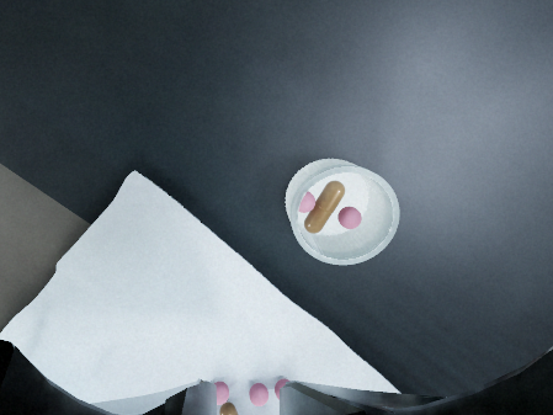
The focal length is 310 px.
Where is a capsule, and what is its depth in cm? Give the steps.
Pixel: (314, 221)
Edges: (307, 231), (340, 182)
Apparent size = √((340 − 307)² + (231 − 182)²) = 59 px
Real size ≈ 2.0 cm
Distance from the camera = focal length × real size ÷ apparent size = 310 × 2.0 ÷ 59 = 10.5 cm
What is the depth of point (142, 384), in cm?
13.2
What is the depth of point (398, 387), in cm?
12.9
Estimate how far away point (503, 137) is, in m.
0.11
